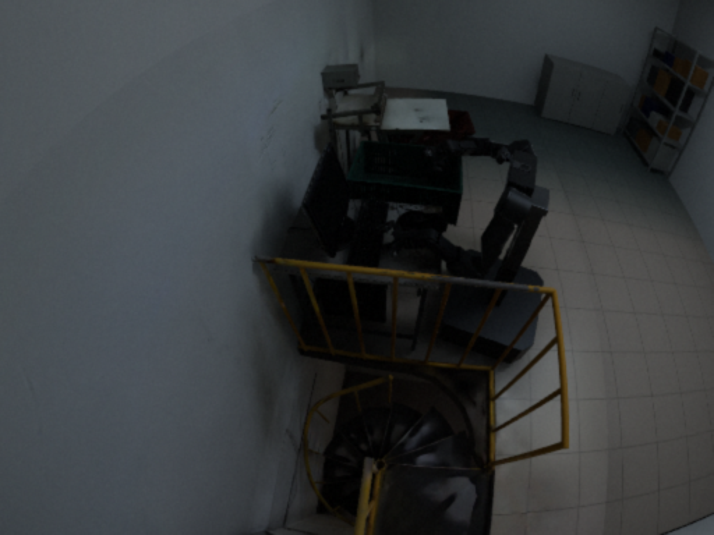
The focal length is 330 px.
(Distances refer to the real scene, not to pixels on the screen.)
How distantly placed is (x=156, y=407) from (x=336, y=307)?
139.9cm

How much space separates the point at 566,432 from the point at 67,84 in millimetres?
1560

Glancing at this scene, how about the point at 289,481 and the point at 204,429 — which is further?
the point at 289,481

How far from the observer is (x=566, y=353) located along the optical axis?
73.75 inches

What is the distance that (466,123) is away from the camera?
8.034 feet

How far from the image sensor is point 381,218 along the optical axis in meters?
1.59

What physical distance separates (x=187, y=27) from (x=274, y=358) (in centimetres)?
152.5

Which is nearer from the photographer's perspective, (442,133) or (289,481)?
(289,481)

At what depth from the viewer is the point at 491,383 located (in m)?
1.79

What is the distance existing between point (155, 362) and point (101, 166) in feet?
1.73

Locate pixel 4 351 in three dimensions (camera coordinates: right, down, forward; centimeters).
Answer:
(-60.2, 14.4, 32.9)

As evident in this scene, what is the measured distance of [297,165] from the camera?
176.4 centimetres

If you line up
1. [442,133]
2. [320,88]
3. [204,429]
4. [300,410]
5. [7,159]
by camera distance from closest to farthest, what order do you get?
[7,159]
[204,429]
[320,88]
[300,410]
[442,133]

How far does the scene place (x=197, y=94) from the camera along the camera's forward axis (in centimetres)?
82.1

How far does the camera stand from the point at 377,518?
1.41 metres

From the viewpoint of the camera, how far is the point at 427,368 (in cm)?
193.2

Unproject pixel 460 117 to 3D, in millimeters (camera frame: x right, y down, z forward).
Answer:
(898, -1296, 2597)
